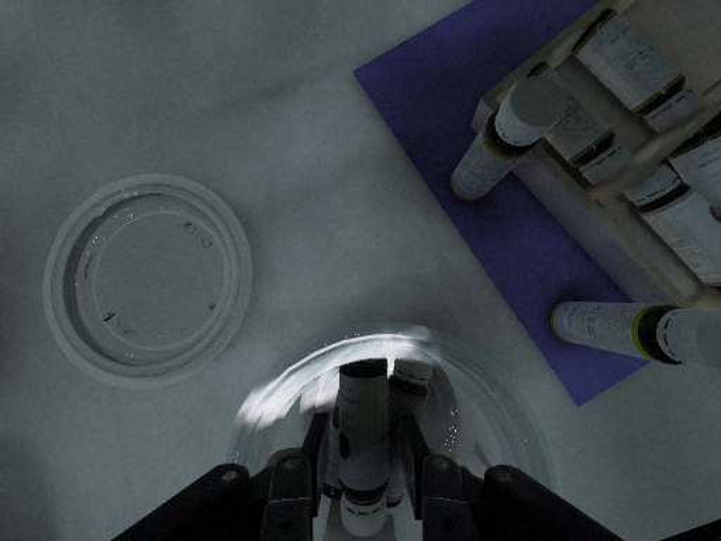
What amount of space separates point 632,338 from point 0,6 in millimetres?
463

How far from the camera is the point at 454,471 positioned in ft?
0.287

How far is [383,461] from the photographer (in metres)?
0.129

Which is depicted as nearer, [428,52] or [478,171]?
[478,171]

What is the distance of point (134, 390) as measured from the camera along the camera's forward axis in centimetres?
17.9

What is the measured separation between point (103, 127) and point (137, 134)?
0.086ft

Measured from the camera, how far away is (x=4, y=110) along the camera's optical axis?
0.665ft

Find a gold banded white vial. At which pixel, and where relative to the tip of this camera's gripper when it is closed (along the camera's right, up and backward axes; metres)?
[606,48], offset (0.147, 0.213, -0.030)

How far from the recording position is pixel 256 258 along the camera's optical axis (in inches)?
7.25

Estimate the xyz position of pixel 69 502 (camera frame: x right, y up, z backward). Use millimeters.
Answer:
(-183, -146, -173)

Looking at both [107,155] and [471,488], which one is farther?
[107,155]

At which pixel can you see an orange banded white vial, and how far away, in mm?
(502, 158), 125 mm

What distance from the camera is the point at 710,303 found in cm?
15.7

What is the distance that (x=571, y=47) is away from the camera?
17.5 centimetres

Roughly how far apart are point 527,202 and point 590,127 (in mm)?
49

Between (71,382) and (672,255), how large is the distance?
39.2 cm

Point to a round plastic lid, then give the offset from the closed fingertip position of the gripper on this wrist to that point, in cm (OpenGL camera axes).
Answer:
(187, 259), offset (-11.5, 8.7, -4.7)

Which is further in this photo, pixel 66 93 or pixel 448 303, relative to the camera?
pixel 66 93

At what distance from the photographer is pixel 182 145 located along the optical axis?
0.194m

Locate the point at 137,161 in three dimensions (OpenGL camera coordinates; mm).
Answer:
(-157, 77, -195)

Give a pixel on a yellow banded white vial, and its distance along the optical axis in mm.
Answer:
[618, 333], 122 mm
